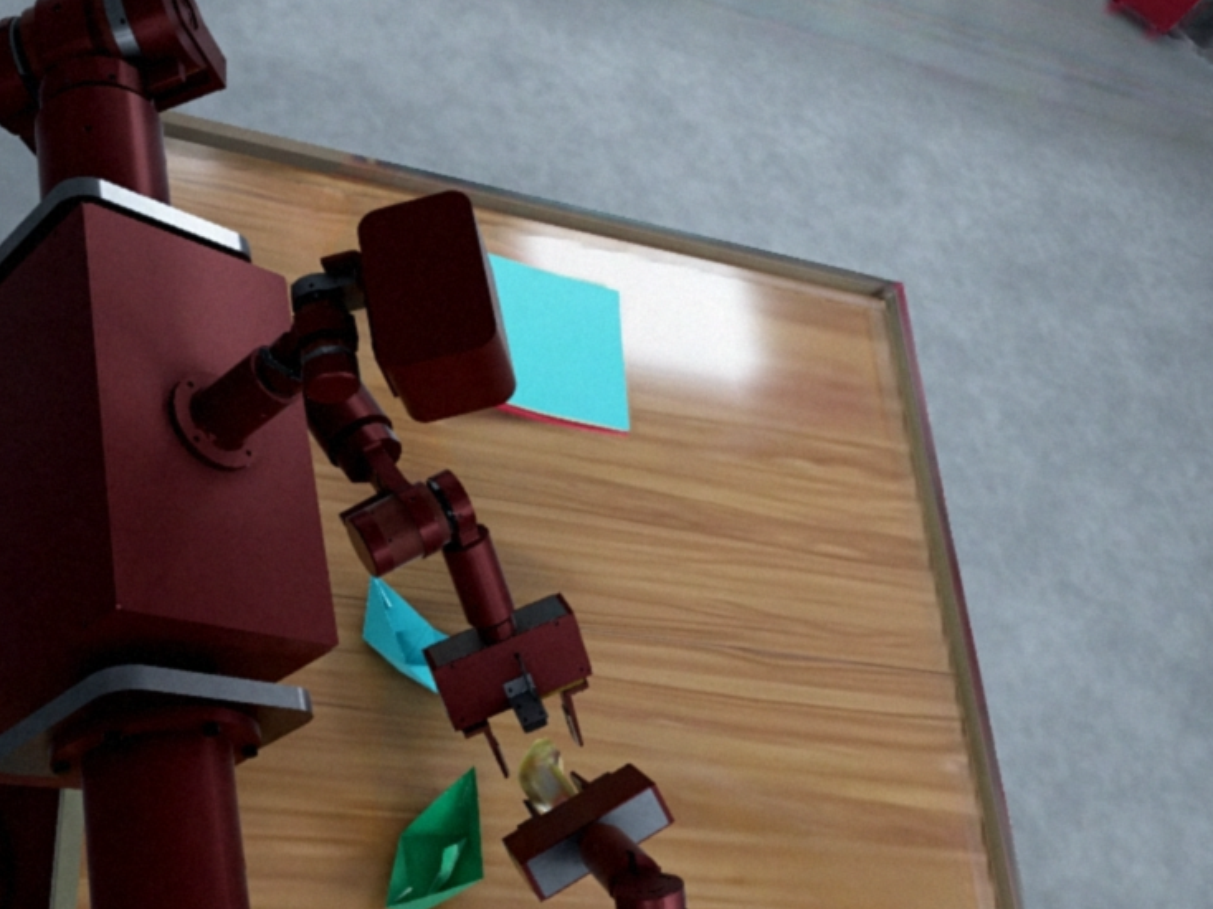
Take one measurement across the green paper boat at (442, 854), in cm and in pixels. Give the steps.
True size ~ 13.5 cm
Endpoints: (431, 907), (458, 778)
Size in pixels = sqrt((458 - 431)**2 + (907 - 778)**2) = 132 px
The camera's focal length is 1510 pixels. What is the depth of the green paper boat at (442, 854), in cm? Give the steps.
Distance = focal length * true size / size in pixels = 1510 * 13.5 / 132 = 154.4 cm
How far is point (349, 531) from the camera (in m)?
1.314
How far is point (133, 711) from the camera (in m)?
0.889
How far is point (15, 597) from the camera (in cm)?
93.6
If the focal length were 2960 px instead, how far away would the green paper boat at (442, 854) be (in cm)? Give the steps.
Distance = focal length * true size / size in pixels = 2960 * 13.5 / 132 = 302.7 cm
